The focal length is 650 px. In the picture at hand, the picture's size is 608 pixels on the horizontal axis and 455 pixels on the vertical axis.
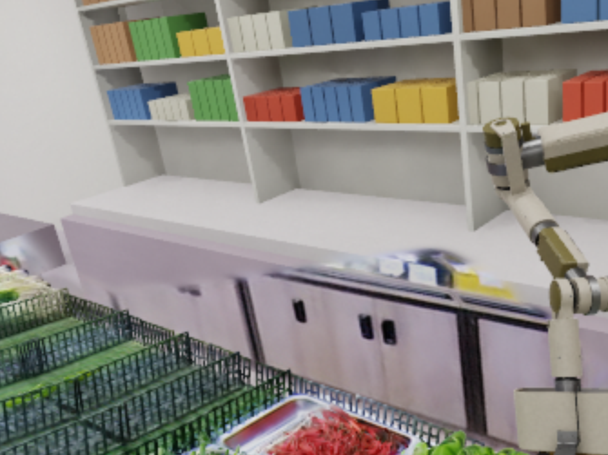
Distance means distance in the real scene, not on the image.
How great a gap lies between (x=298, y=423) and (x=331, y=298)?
1188 mm

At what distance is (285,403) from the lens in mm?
1630

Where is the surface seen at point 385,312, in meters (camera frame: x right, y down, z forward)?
(0.325, 0.338, 2.549)

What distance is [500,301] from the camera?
2217mm

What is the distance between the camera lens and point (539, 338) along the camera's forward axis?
207.8cm

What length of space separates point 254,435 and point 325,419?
172 mm

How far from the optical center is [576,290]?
2.885 feet

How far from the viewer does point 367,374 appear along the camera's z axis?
2.753m

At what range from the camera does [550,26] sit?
2214 millimetres

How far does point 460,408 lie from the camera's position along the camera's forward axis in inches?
95.98

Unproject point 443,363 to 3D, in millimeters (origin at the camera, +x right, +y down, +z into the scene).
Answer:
(532, 518, 2420)

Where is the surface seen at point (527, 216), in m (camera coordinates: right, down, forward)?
(0.379, -0.019, 1.078)

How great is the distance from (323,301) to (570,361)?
6.417ft

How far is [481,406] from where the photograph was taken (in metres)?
2.356

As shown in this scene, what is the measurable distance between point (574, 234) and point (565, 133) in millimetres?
1507

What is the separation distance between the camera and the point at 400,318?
250.3cm
